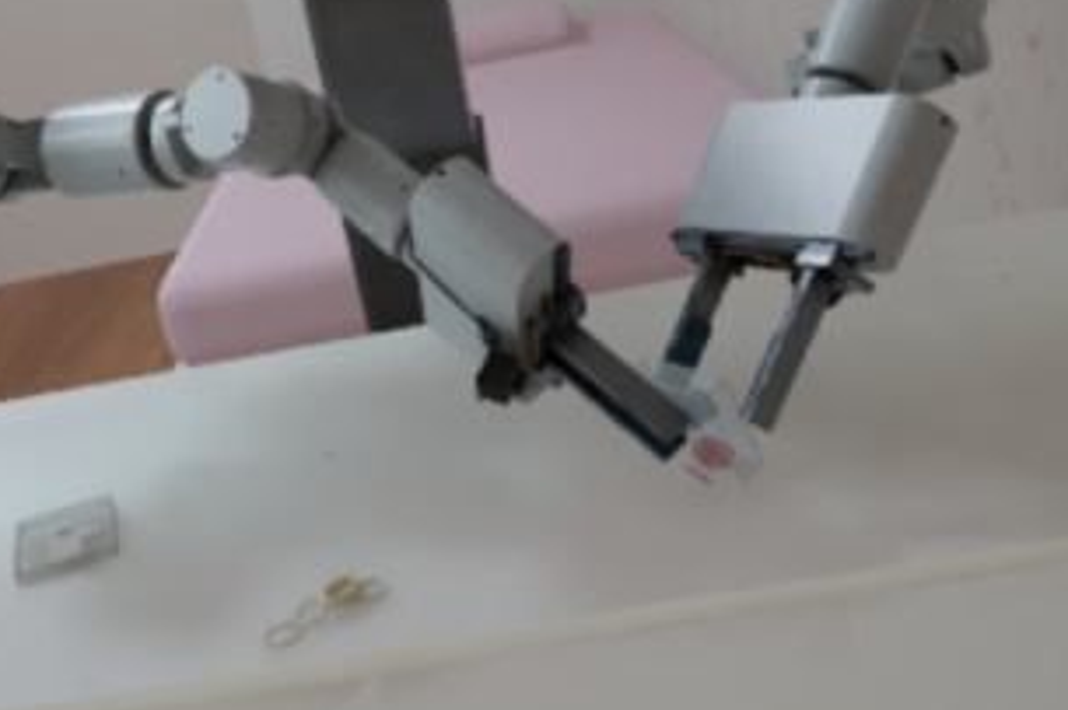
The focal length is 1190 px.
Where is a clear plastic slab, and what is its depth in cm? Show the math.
Location: (68, 536)
Opposite edges: (14, 556), (118, 521)
Span in pixels = sqrt((118 - 14)**2 + (556 - 521)**2) = 110 px
Real span ~ 6.9 cm
Depth = focal length * real span / span in pixels = 1190 * 6.9 / 110 = 74.6 cm
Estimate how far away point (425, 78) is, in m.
1.036
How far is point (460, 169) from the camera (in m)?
0.688
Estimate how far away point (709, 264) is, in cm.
73.2
